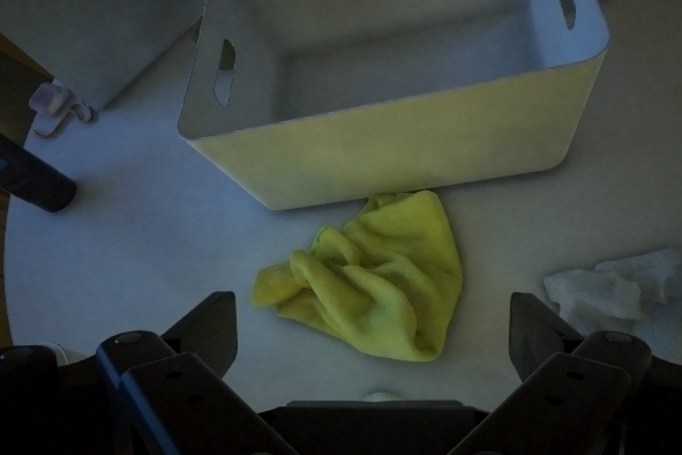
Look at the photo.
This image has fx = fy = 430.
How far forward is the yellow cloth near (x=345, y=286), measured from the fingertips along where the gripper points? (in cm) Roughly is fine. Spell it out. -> Twenty-six centimetres
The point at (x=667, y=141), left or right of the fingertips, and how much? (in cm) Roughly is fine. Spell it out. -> Right by thirty centimetres
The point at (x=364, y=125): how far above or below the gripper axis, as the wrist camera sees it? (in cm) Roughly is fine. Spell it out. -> Up by eight centimetres
